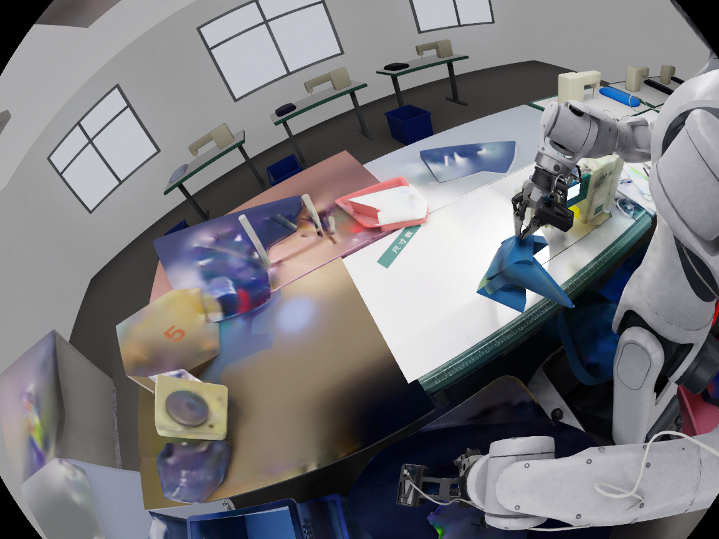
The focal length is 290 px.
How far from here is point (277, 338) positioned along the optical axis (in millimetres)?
861

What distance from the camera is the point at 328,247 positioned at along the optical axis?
3.472ft

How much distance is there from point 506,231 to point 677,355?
64.7cm

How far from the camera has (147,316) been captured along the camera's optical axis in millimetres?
853

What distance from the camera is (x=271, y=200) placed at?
4.721 ft

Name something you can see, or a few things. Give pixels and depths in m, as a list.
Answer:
- dark purple package [189, 483]: 0.538 m
- dark rounded panel [501, 391]: 0.668 m
- yellow box [206, 412]: 0.623 m

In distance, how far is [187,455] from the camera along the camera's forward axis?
569 millimetres

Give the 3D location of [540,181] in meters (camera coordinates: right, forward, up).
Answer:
(0.335, 0.442, 0.167)

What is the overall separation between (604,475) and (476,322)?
0.572 m

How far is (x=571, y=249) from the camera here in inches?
28.53

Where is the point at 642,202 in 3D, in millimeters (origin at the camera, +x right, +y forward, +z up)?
(1120, 719, 278)

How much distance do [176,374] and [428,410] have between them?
72.2 cm

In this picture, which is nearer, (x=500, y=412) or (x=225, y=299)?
(x=500, y=412)

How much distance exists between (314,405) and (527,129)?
1586mm

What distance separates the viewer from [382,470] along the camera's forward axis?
0.601 m

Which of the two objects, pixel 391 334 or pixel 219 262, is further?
pixel 219 262

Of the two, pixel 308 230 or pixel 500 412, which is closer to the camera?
pixel 500 412

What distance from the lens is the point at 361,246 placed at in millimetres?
1021
